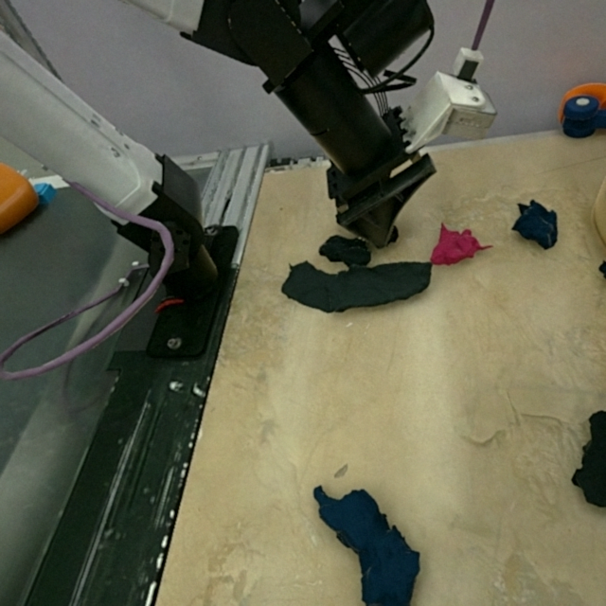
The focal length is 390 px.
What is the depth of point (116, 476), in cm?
36.3
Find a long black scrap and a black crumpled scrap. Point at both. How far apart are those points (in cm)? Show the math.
Long black scrap: at (319, 296), depth ≈ 44.2 cm
Black crumpled scrap: at (347, 249), depth ≈ 45.3 cm
Gap across the image ≈ 6.4 cm
Depth gap = 45.3 − 44.2 = 1.1 cm
Total distance = √(gap across the image² + depth gap²) = √(6.4² + 1.1²) = 6.5 cm
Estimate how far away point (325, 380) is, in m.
0.382
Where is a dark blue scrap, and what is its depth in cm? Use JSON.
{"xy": [358, 509], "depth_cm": 29.0}
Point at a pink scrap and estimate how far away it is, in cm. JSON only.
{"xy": [456, 244], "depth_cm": 42.6}
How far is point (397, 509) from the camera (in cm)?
30.4
